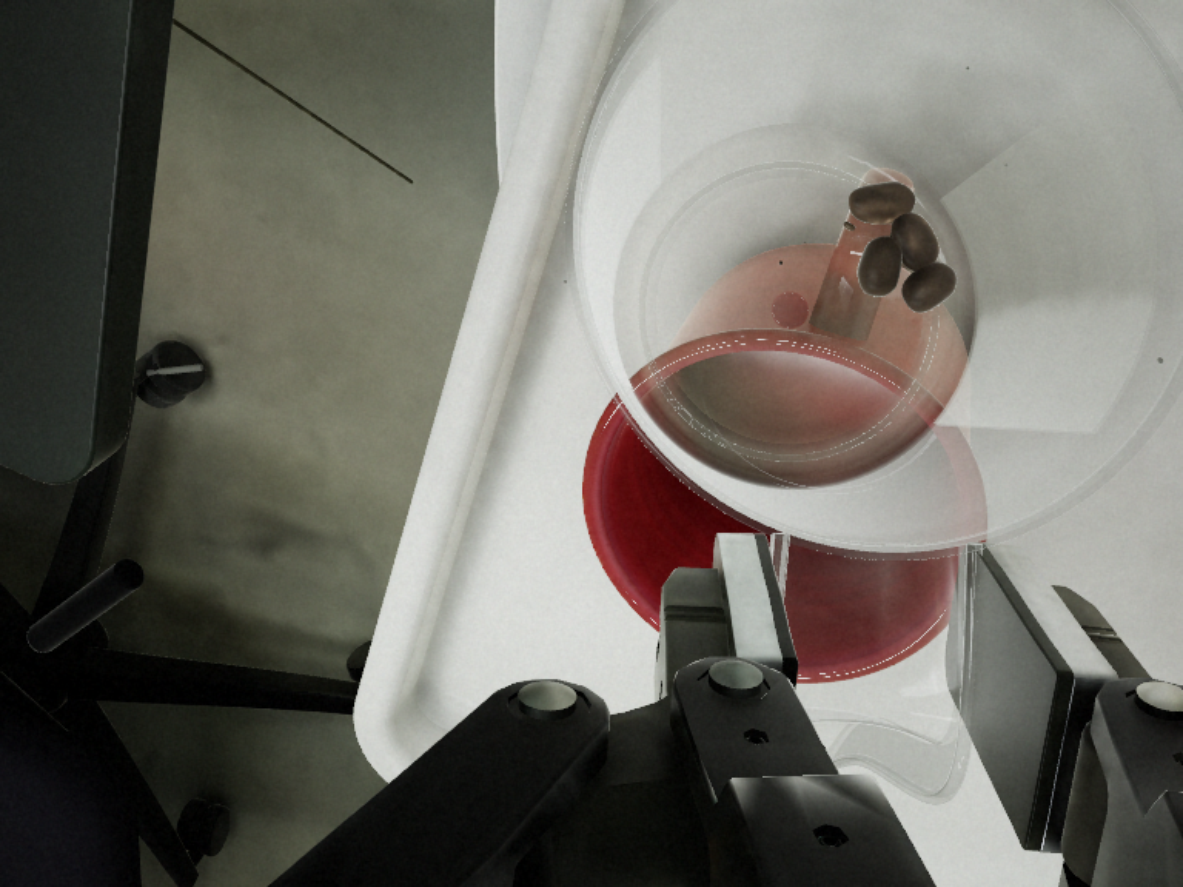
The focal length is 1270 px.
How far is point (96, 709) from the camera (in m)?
1.431
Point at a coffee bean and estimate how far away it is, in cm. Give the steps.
Position in the image: (883, 202)
Endpoints: (849, 203), (914, 203)
Size in the image = 914 - 849 = 65 px
Physical size ≈ 1.2 cm
Depth = focal length × physical size / size in the image = 1270 × 1.2 / 65 = 23.4 cm
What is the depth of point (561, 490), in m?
0.395
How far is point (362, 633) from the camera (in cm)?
144.6
